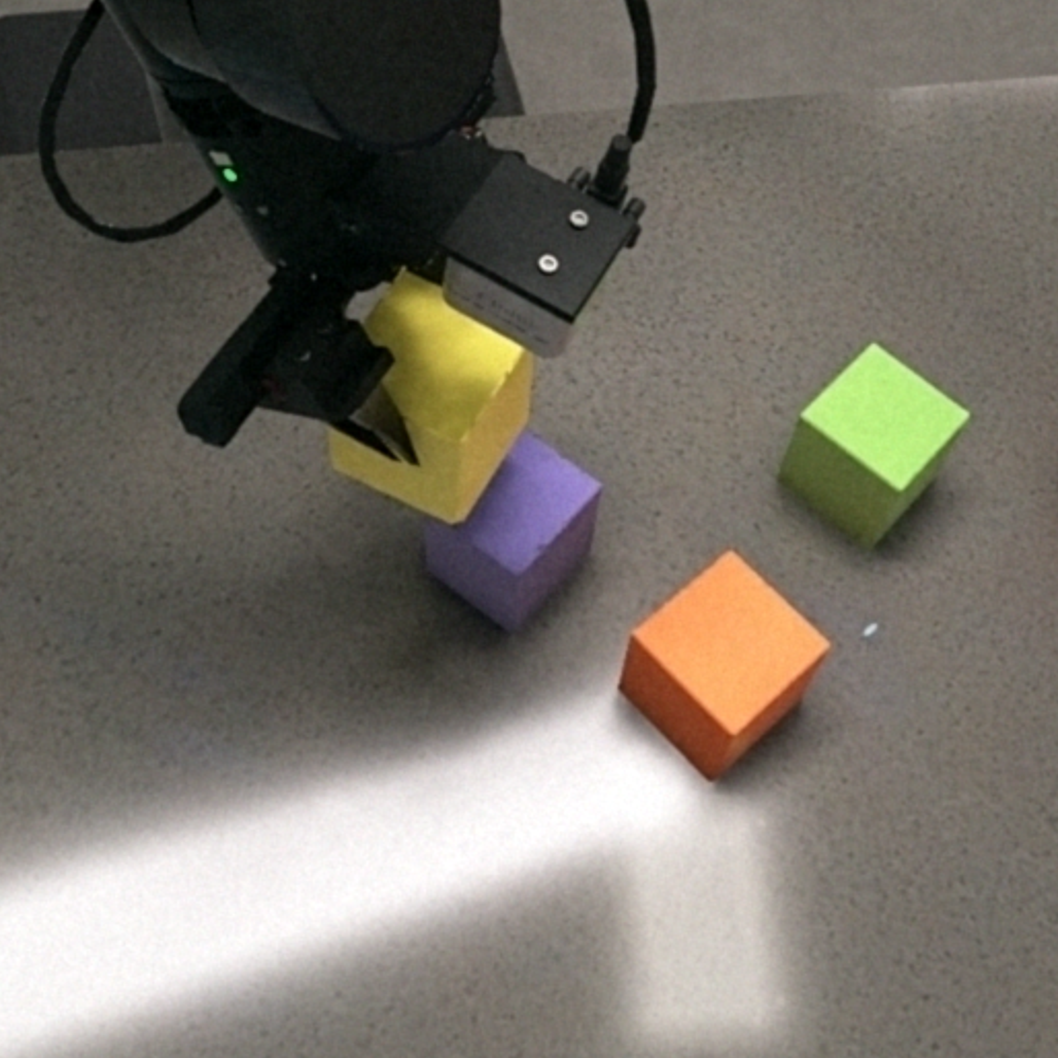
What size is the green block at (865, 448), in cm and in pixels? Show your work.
Real size ~ 7.7 cm
Endpoints: (817, 510), (920, 379)
Apparent size = sqrt((920 - 817)**2 + (510 - 379)**2) = 167 px
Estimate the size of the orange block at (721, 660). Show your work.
Real size ~ 7.8 cm
Endpoints: (654, 727), (783, 599)
Apparent size = sqrt((783 - 654)**2 + (727 - 599)**2) = 182 px
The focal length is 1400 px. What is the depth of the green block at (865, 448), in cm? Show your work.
Depth = focal length * real size / apparent size = 1400 * 7.7 / 167 = 64.6 cm
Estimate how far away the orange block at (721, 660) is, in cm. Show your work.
Depth = focal length * real size / apparent size = 1400 * 7.8 / 182 = 60.0 cm
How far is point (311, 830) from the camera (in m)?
0.55
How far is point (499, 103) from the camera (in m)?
1.44
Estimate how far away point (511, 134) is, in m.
0.74
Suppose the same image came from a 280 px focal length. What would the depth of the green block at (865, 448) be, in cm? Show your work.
Depth = focal length * real size / apparent size = 280 * 7.7 / 167 = 12.9 cm
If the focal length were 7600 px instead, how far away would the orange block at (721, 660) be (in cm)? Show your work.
Depth = focal length * real size / apparent size = 7600 * 7.8 / 182 = 325.7 cm
